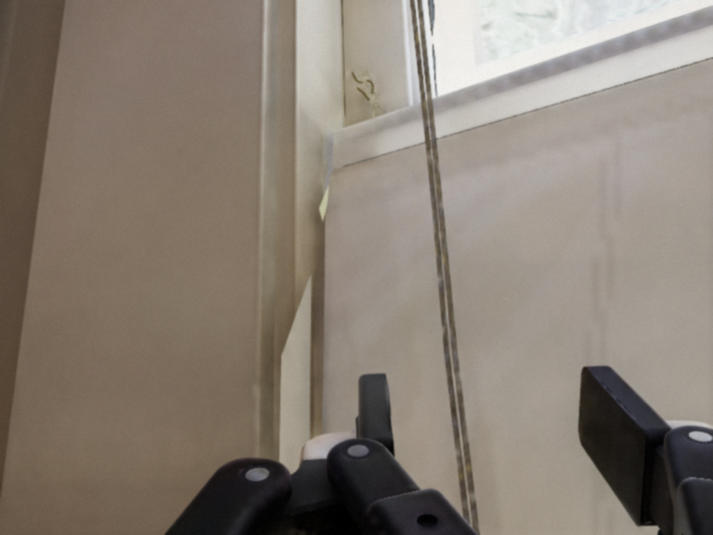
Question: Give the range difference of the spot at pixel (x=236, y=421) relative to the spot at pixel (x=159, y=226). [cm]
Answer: -4.9 centimetres

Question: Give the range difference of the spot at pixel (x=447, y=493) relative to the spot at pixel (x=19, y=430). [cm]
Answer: -8.9 centimetres

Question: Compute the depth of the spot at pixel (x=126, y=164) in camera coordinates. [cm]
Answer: 32.6 centimetres

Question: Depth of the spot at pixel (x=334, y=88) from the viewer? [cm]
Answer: 34.0 centimetres

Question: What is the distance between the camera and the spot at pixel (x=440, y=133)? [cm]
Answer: 28.5 centimetres

